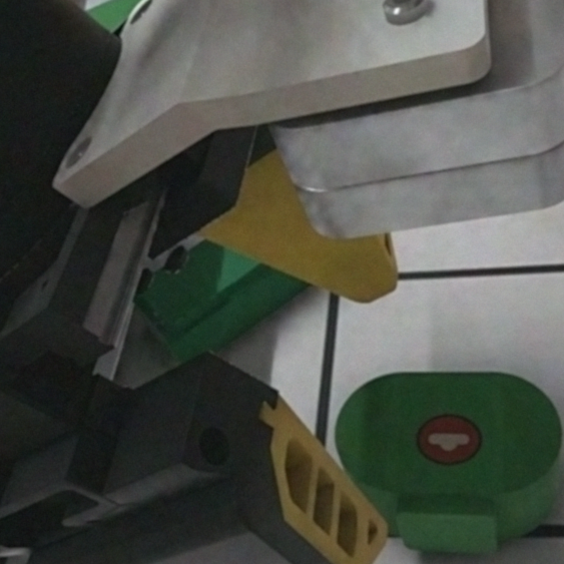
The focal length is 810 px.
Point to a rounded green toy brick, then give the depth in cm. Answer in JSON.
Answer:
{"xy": [487, 459], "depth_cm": 21.5}

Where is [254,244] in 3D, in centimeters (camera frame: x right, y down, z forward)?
(-0.7, -1.0, 22.2)

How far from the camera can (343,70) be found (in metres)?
0.10

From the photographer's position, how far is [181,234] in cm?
15.0

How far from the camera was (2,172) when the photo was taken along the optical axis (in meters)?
0.13

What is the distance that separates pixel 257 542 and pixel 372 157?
0.201 ft

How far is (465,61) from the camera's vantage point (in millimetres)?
94

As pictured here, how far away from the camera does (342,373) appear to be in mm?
282

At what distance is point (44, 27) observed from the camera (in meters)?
0.13

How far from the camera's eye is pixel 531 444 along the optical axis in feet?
0.70

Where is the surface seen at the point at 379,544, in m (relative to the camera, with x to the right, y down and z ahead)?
(0.021, 0.056, 0.171)

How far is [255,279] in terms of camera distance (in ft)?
0.96

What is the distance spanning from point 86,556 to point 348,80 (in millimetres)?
96

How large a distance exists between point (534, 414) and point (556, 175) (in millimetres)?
129
